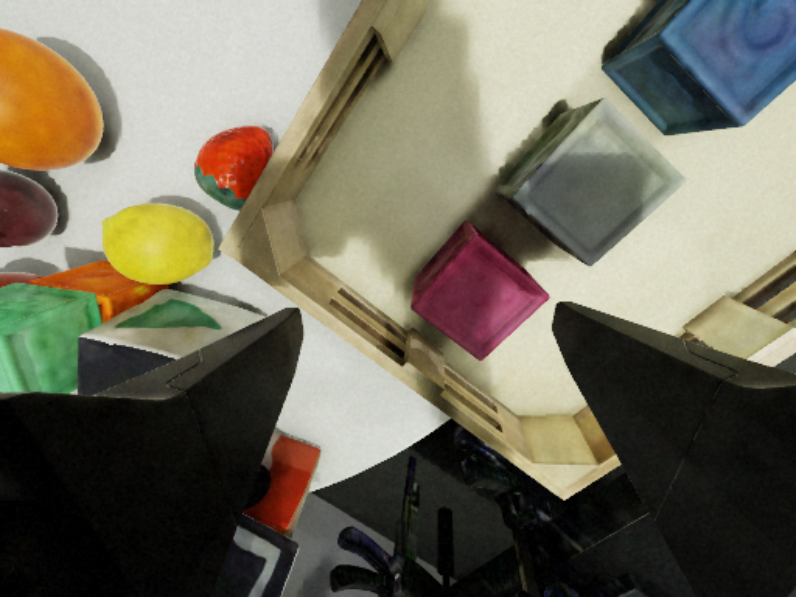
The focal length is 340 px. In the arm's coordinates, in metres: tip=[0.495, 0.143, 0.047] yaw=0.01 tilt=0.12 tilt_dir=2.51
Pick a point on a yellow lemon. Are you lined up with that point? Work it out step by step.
Yellow lemon: pixel (145, 235)
Going straight down, the gripper lands at: (431, 237)
Gap right in the image ≈ -0.169 m
Gap up in the image ≈ 0.011 m
Image right, in the arm's axes = (cos(yaw), sin(yaw)) = (cos(0.01), sin(0.01)) = (1.000, 0.010)
Image up, in the arm's axes = (-sin(yaw), cos(yaw)) = (-0.010, 1.000)
Move = gap right × image right + gap up × image up = -0.169 × (1.000, 0.010) + 0.011 × (-0.010, 1.000) = (-0.169, 0.009) m
Goal = tip + move = (0.495, 0.143) + (-0.169, 0.009) = (0.326, 0.152) m
Distance to move = √((-0.169)² + 0.009²) = 0.169 m
Lined up (within 0.02 m)? 0.169 ≥ 0.02, so no
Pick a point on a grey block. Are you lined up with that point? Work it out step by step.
Grey block: pixel (605, 164)
Going straight down, the gripper lands at: (431, 237)
Gap right in the image ≈ 0.078 m
Gap up in the image ≈ 0.044 m
Image right, in the arm's axes = (cos(yaw), sin(yaw)) = (cos(0.01), sin(0.01)) = (1.000, 0.010)
Image up, in the arm's axes = (-sin(yaw), cos(yaw)) = (-0.010, 1.000)
Move = gap right × image right + gap up × image up = 0.078 × (1.000, 0.010) + 0.044 × (-0.010, 1.000) = (0.078, 0.045) m
Goal = tip + move = (0.495, 0.143) + (0.078, 0.045) = (0.573, 0.188) m
Distance to move = √(0.078² + 0.045²) = 0.090 m
Lined up (within 0.02 m)? 0.090 ≥ 0.02, so no
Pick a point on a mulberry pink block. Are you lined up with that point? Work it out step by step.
Mulberry pink block: pixel (490, 282)
Going straight down, the gripper lands at: (431, 237)
Gap right in the image ≈ 0.032 m
Gap up in the image ≈ -0.014 m
Image right, in the arm's axes = (cos(yaw), sin(yaw)) = (cos(0.01), sin(0.01)) = (1.000, 0.010)
Image up, in the arm's axes = (-sin(yaw), cos(yaw)) = (-0.010, 1.000)
Move = gap right × image right + gap up × image up = 0.032 × (1.000, 0.010) + (-0.014) × (-0.010, 1.000) = (0.032, -0.014) m
Goal = tip + move = (0.495, 0.143) + (0.032, -0.014) = (0.527, 0.129) m
Distance to move = √(0.032² + (-0.014)²) = 0.035 m
Lined up (within 0.02 m)? 0.035 ≥ 0.02, so no
